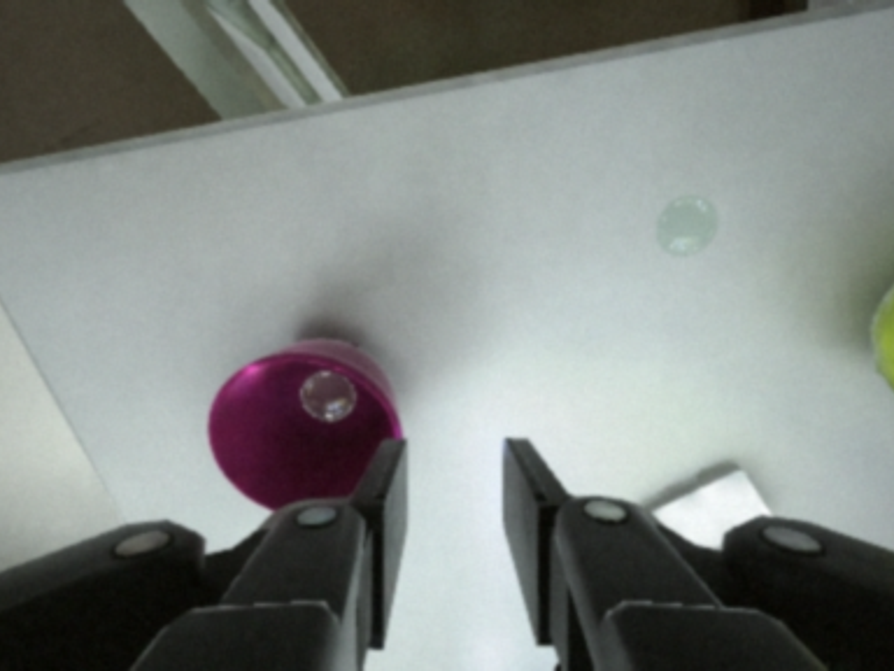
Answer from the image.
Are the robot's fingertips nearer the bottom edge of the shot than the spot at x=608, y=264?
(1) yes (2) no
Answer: (1) yes
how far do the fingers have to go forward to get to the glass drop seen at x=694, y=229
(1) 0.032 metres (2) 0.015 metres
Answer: (1) 0.032 metres
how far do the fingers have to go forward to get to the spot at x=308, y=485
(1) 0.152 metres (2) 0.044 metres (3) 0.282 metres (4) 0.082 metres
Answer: (2) 0.044 metres
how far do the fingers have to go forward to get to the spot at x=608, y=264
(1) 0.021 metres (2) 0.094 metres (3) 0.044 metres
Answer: (3) 0.044 metres
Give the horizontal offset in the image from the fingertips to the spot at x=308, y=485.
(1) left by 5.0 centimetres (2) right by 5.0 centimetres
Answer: (1) left by 5.0 centimetres
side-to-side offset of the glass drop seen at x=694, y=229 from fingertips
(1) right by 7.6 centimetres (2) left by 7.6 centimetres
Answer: (1) right by 7.6 centimetres
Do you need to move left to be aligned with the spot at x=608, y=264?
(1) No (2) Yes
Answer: (1) No
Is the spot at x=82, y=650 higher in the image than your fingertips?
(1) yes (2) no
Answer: (2) no
